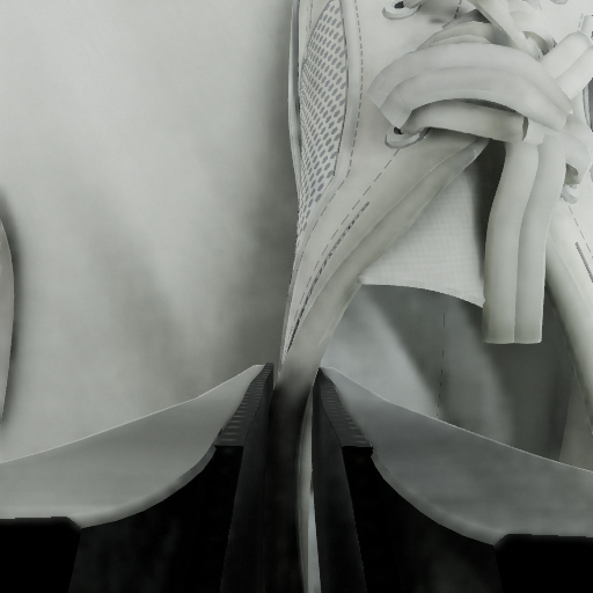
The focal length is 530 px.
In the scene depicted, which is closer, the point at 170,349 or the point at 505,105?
the point at 505,105

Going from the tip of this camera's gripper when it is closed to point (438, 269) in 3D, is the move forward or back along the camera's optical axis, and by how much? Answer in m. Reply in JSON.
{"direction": "back", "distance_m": 0.019}

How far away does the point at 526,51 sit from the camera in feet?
0.33

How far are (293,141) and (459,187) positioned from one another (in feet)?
0.24

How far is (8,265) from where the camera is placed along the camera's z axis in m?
0.15

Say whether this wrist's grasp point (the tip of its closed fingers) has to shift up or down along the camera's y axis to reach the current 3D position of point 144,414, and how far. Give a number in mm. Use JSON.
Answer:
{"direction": "down", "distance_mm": 23}

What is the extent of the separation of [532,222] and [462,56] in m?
0.03

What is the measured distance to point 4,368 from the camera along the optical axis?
0.488 feet

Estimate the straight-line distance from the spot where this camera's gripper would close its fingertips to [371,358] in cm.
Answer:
3.8

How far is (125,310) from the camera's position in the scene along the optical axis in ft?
0.52

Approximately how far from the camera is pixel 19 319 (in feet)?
0.52

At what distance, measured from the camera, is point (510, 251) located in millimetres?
76

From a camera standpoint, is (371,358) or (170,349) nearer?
(371,358)

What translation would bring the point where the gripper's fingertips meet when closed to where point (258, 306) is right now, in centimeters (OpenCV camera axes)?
(-1.1, -0.8, 6.7)

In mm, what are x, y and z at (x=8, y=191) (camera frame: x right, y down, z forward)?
(-89, -32, 165)

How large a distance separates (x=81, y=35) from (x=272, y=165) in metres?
0.08

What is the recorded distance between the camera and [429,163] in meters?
0.08

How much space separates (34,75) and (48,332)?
0.276 ft

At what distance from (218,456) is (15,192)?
155mm

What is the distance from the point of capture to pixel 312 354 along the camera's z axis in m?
0.08

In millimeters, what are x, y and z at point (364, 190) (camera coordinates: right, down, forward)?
(10, -16, 82)

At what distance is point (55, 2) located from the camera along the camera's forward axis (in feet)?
0.58

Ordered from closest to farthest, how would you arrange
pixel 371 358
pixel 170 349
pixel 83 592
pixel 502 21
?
pixel 83 592, pixel 502 21, pixel 371 358, pixel 170 349

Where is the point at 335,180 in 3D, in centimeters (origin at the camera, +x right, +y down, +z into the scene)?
(0.6, -1.9, 8.8)

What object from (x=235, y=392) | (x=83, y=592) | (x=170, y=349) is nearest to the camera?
(x=83, y=592)

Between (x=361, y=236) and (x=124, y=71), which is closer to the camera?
(x=361, y=236)

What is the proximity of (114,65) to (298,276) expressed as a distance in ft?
0.42
